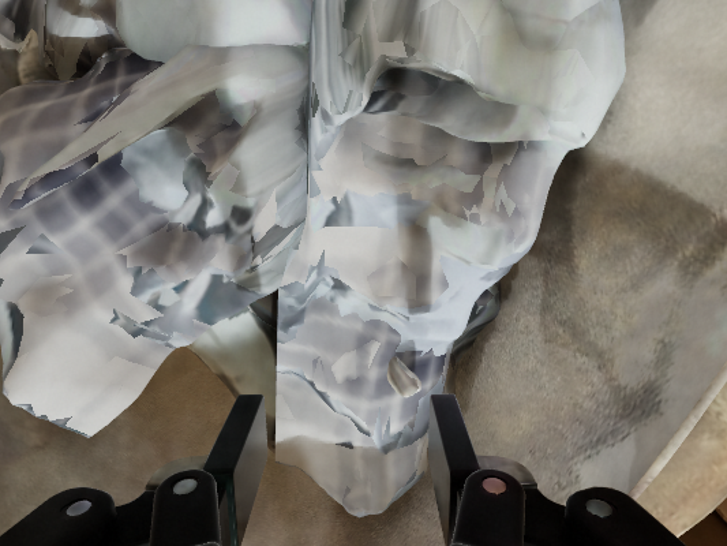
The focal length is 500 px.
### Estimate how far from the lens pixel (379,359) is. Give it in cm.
18.0cm.

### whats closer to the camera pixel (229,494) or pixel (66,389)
Pixel (229,494).

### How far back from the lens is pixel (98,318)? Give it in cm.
16.9cm.

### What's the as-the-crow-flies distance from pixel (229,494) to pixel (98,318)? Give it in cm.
9.1cm.

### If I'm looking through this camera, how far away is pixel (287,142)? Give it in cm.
16.1cm.

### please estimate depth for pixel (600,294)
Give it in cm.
15.3cm.

